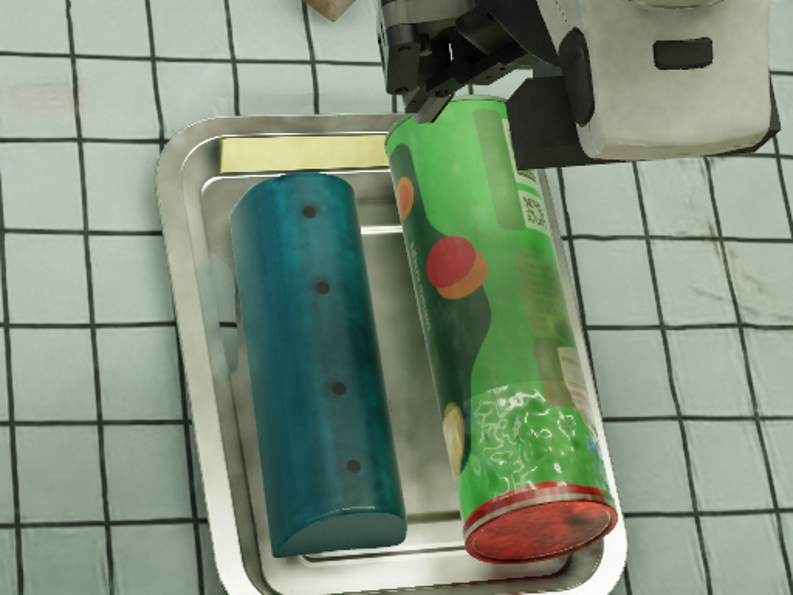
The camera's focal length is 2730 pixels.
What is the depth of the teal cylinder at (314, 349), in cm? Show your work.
Physical span ≈ 17.0 cm
Opposite edges: (292, 173), (341, 549)
Span in pixels = √((341 − 292)² + (549 − 173)²) = 379 px
Depth = focal length × physical span ÷ span in pixels = 2730 × 17.0 ÷ 379 = 122.5 cm
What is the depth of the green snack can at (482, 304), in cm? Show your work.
Physical span ≈ 6.4 cm
Opposite edges: (419, 318), (563, 288)
Span in pixels = √((563 − 419)² + (318 − 288)²) = 147 px
Depth = focal length × physical span ÷ span in pixels = 2730 × 6.4 ÷ 147 = 118.9 cm
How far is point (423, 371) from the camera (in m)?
1.228
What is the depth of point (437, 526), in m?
1.192
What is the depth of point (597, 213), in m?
1.289
